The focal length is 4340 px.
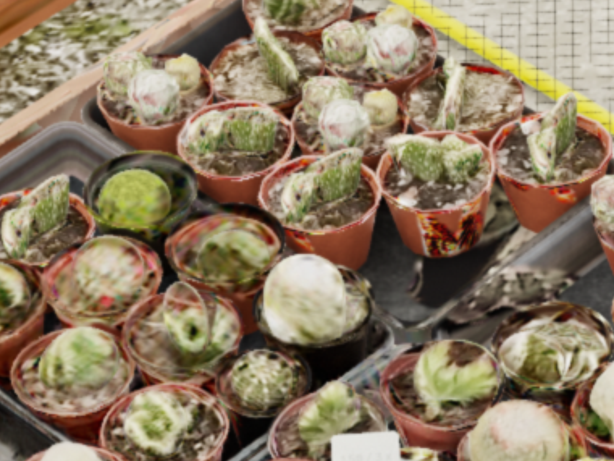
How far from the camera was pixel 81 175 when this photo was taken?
3.703 metres

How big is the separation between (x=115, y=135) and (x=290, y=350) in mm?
358

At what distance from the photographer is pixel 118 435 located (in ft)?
11.080

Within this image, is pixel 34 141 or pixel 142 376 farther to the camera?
pixel 34 141

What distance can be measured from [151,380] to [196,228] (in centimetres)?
16.6

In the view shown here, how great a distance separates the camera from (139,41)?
3842mm

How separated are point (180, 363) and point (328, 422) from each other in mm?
154

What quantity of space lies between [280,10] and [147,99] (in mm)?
167

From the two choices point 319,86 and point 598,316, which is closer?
point 598,316

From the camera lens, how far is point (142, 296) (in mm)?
3490

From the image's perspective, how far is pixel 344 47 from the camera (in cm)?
367.2

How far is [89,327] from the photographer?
3.433 meters

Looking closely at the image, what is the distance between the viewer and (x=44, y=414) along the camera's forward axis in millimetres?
3401

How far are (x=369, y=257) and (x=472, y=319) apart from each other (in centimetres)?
14.5

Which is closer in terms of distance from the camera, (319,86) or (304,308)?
(304,308)

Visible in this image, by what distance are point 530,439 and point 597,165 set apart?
366 millimetres

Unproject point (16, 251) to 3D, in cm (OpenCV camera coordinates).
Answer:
(-23.6, 1.7, 353.3)

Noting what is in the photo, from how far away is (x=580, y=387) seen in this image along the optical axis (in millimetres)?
3350

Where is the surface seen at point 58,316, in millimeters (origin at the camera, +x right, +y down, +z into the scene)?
(-199, 69, 3495)

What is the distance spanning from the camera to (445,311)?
11.388 ft

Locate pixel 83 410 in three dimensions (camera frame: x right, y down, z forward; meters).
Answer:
(-0.174, 0.140, 3.384)
